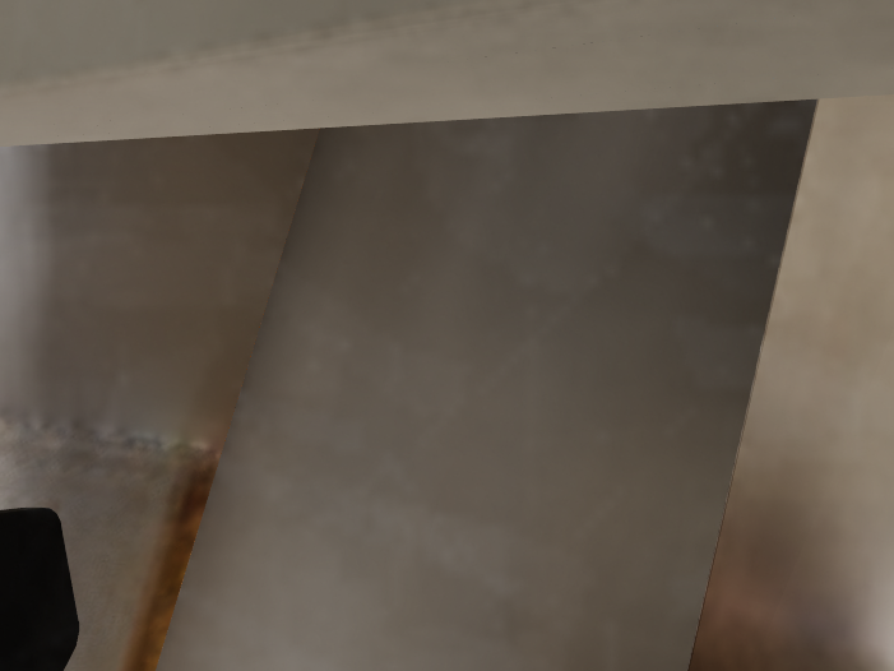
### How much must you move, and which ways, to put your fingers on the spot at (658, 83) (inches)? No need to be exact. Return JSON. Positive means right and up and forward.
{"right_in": 0, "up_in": 2, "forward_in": 0}

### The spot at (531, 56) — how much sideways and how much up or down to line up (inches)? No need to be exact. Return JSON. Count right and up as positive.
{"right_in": 0, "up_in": 2}

